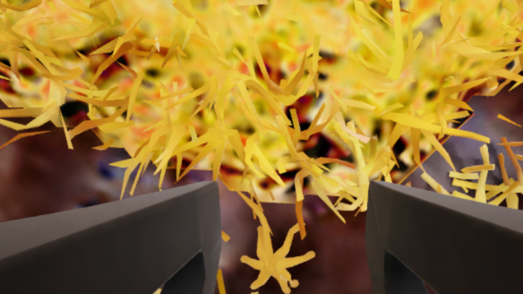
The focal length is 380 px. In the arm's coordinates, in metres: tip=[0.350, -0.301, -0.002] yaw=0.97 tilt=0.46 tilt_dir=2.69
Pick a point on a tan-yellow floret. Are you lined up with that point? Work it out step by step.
Tan-yellow floret: pixel (278, 262)
Where the gripper would land: (300, 202)
Error right in the picture ≈ -0.005 m
Error up in the picture ≈ -0.014 m
Picture right, in the arm's axes = (cos(yaw), sin(yaw)) = (cos(0.97), sin(0.97)) = (0.565, 0.825)
Picture up, in the arm's axes = (-sin(yaw), cos(yaw)) = (-0.825, 0.565)
Move = error right × picture right + error up × picture up = -0.005 × (0.565, 0.825) + (-0.014) × (-0.825, 0.565) = (0.009, -0.012) m
Target = tip + move = (0.350, -0.301) + (0.009, -0.012) = (0.359, -0.313) m
Distance to move = √(0.009² + (-0.012)²) = 0.015 m
Lined up (within 0.02 m)? 0.015 < 0.02, so yes
